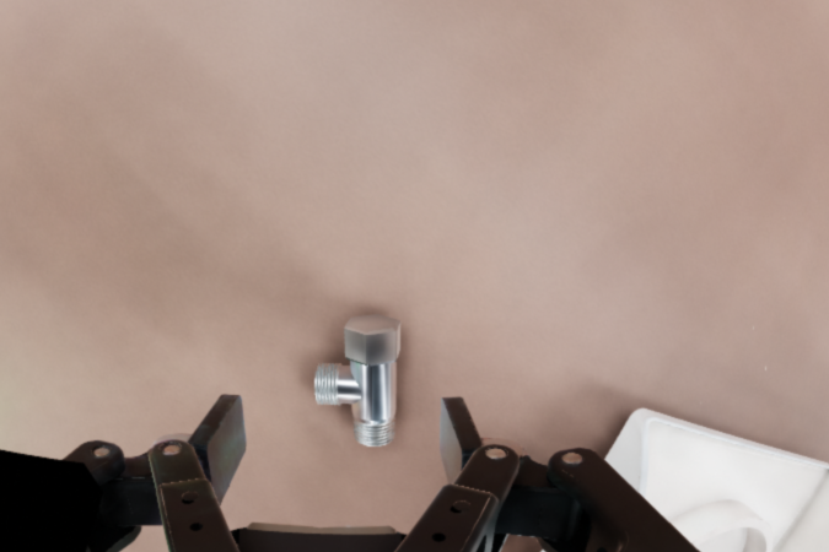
hand lateral shift for pixel (x=765, y=133)	247 mm to the right
fingertip-to-silver metal pipe fitting at (x=373, y=363) distance	38 mm
Wrist-cam up/down from the tool axis toward pixel (x=765, y=133)	up
